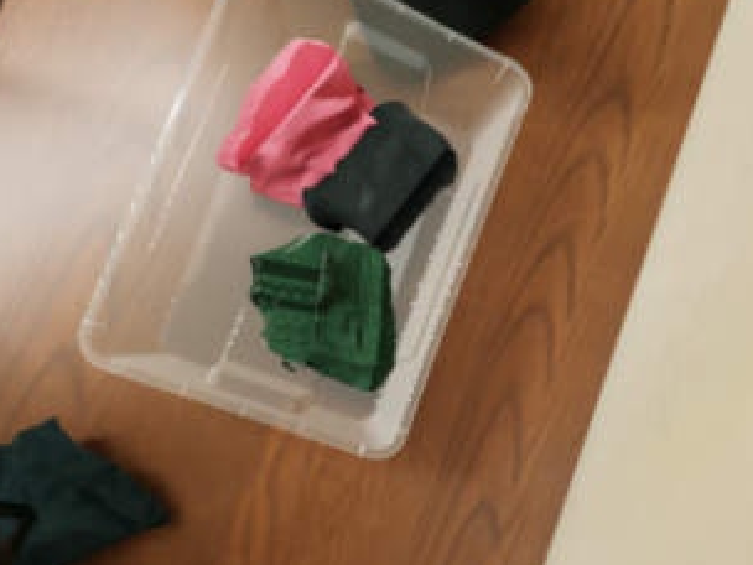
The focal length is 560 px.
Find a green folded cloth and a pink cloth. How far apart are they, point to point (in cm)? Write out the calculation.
Green folded cloth: pixel (320, 315), depth ~ 51.1 cm
Pink cloth: pixel (291, 100), depth ~ 53.9 cm
Gap across the image ~ 21.2 cm
Depth gap = 53.9 - 51.1 = 2.8 cm
Straight-line distance = sqrt(gap across the image**2 + depth gap**2) = sqrt(21.2**2 + 2.8**2) = 21.4 cm
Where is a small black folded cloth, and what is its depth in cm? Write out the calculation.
Pixel: (385, 189)
Edge pixels: (348, 153), (420, 215)
Apparent span = sqrt((420 - 348)**2 + (215 - 153)**2) = 95 px
Physical span ~ 9.2 cm
Distance = focal length * physical span / apparent span = 560 * 9.2 / 95 = 54.2 cm
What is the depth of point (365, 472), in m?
0.627
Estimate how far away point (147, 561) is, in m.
0.579
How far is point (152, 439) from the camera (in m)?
0.580
